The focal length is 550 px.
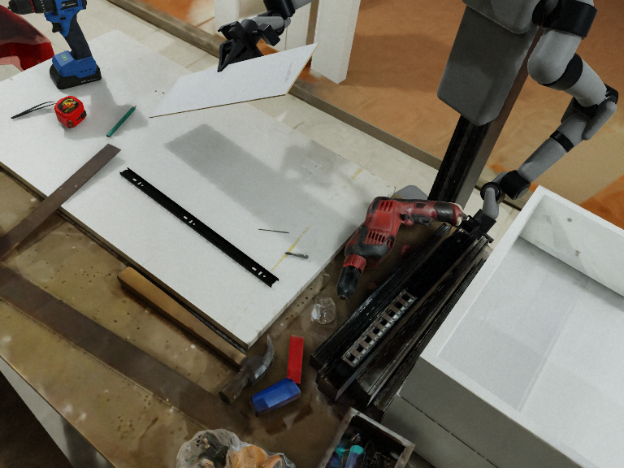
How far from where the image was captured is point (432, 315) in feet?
3.409

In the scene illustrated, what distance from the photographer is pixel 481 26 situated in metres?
1.324

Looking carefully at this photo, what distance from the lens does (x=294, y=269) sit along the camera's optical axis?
110.3 cm

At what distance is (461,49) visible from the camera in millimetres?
1396

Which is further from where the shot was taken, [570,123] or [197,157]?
[570,123]

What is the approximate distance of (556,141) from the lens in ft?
4.682

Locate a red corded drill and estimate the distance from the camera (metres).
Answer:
[366, 253], 1.104 metres

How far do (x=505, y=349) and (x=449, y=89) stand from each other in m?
0.815

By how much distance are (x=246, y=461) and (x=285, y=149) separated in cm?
74.7

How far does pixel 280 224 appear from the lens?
1.175 m

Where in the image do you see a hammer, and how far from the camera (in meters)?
(248, 371), 0.942 meters

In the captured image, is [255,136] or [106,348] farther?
[255,136]

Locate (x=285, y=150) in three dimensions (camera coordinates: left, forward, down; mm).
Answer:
(64, 1330, -202)

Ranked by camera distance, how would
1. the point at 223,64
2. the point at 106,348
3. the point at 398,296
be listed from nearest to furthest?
the point at 106,348 < the point at 398,296 < the point at 223,64

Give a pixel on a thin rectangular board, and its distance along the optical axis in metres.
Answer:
[194,86], 1.239 metres

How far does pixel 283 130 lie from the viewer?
1.379 meters

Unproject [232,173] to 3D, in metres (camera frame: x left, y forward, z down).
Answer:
(0.181, 1.259, -0.139)

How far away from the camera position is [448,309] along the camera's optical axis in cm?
106.9

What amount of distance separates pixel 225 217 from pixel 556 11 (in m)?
0.832

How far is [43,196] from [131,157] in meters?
0.204
